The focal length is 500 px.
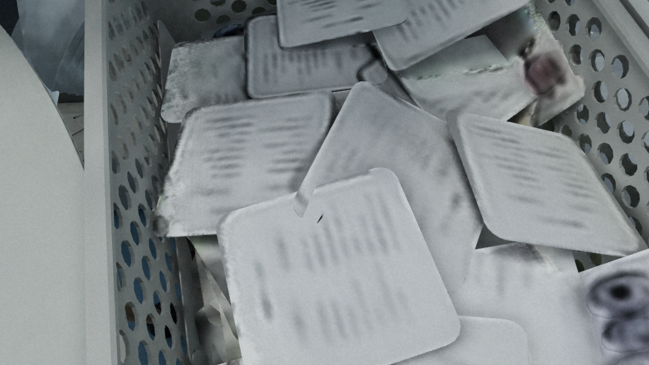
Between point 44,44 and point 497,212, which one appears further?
point 44,44

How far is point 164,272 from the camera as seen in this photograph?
0.184 meters

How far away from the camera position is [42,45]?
305mm

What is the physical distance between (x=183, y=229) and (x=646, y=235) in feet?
0.556

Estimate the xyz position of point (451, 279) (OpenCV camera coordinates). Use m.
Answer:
(0.043, 0.033, 0.169)

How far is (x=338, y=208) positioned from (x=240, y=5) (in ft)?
0.701

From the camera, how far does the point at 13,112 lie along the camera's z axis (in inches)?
8.21

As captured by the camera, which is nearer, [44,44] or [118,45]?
[118,45]

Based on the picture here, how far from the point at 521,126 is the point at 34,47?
0.938ft

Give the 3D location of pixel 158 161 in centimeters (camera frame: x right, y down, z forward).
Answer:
(-6.9, -0.9, 21.1)

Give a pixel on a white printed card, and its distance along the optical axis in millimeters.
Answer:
(533, 165), 188 millimeters

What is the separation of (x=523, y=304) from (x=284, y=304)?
0.081 metres

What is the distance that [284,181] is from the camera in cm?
18.2

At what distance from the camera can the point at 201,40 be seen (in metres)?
0.255

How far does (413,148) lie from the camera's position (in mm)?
190

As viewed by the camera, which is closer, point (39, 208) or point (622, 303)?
point (622, 303)

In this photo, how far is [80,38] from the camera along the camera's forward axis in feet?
0.922

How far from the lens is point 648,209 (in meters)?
0.181
